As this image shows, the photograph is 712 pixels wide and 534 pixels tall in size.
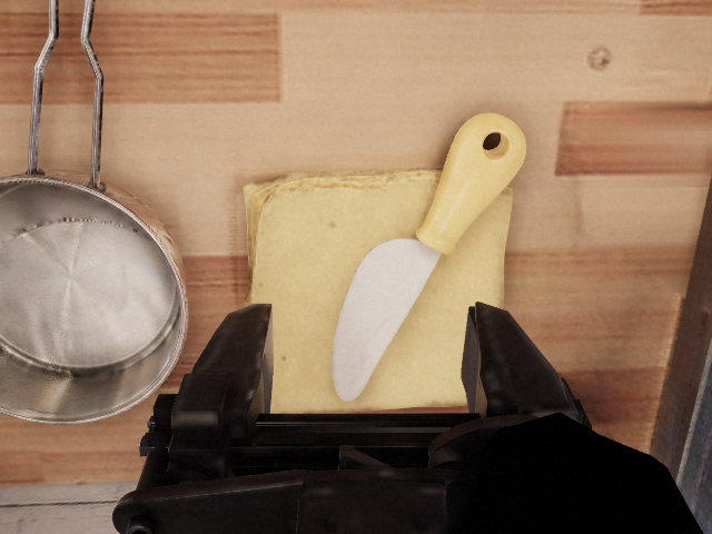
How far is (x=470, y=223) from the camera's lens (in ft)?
0.88

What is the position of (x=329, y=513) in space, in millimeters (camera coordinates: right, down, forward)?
(-5, 44, 126)

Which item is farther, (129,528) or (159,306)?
(159,306)

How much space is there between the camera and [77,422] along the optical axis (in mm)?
274

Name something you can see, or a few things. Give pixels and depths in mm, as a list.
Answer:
- knife [377,276]: 280 mm
- silver metal pot [102,283]: 284 mm

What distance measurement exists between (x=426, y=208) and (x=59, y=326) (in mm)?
158

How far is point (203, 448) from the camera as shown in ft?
0.47

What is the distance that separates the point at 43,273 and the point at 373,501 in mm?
203

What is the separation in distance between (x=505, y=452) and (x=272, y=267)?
26.2 cm

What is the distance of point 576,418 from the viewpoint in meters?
0.14

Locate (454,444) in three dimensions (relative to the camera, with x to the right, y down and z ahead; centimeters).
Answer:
(2.0, 3.6, 14.1)

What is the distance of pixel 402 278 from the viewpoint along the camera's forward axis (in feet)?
0.92

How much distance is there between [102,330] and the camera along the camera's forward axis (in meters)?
0.29

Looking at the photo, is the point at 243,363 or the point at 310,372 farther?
the point at 310,372

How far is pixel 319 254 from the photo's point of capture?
0.28 m

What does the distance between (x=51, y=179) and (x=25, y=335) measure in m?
0.09

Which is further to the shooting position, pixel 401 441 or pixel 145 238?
pixel 145 238

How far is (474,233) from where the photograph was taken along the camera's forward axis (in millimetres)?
281
